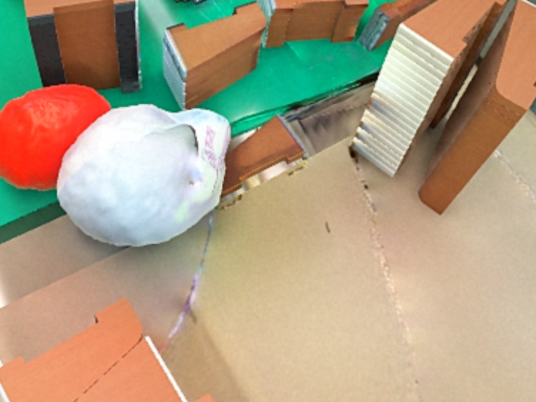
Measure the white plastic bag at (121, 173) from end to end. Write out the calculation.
Real size ~ 22.3 cm
Endpoints: (61, 168), (222, 182)
Size in the image = sqrt((222 - 61)**2 + (182 - 168)**2) = 162 px
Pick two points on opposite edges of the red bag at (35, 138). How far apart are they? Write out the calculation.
Real size ~ 17.5 cm
Endpoints: (6, 180), (73, 84)
Size in the image = sqrt((73 - 6)**2 + (180 - 84)**2) = 117 px
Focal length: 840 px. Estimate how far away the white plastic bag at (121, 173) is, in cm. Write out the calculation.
Depth = focal length * real size / size in the image = 840 * 22.3 / 162 = 115.6 cm
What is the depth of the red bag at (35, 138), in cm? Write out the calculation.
Depth = focal length * real size / size in the image = 840 * 17.5 / 117 = 125.6 cm
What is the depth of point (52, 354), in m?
0.847
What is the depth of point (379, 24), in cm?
136.7
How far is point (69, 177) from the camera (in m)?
1.144
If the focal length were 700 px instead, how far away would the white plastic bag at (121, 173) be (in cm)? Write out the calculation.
Depth = focal length * real size / size in the image = 700 * 22.3 / 162 = 96.4 cm
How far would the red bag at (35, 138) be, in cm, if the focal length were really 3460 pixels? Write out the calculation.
Depth = focal length * real size / size in the image = 3460 * 17.5 / 117 = 517.5 cm
